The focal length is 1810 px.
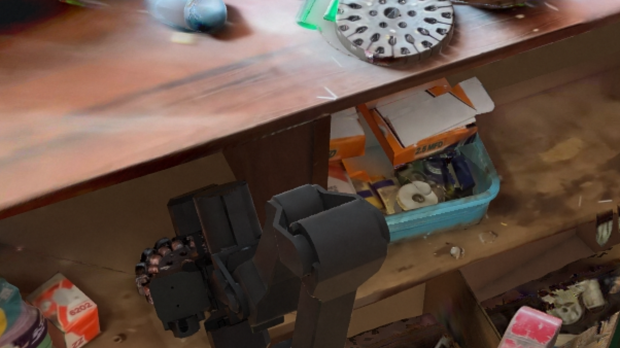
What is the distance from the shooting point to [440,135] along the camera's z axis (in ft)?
6.946

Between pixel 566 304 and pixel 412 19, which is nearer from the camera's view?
pixel 412 19

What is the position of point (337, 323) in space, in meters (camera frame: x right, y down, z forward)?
(0.025, 0.135, 1.631)

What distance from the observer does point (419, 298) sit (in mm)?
2477

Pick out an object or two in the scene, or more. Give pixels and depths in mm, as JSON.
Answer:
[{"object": "slotted grey disc", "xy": [397, 45], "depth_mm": 1826}]

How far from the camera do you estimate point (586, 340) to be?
2.365 metres

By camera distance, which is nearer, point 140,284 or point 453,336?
point 140,284

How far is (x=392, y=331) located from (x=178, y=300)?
0.554 m

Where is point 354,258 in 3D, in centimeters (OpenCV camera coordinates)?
(3.8, 7.1, 152.2)

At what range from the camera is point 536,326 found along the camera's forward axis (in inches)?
68.05

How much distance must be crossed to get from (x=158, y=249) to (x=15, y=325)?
0.717ft

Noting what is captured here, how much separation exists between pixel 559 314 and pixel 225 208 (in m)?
0.786

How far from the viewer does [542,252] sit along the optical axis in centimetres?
261.8

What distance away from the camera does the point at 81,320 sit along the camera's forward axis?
197.9cm

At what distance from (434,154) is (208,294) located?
409 mm

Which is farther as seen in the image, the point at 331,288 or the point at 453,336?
the point at 453,336

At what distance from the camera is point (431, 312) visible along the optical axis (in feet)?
8.102

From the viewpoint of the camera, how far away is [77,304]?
198.9 cm
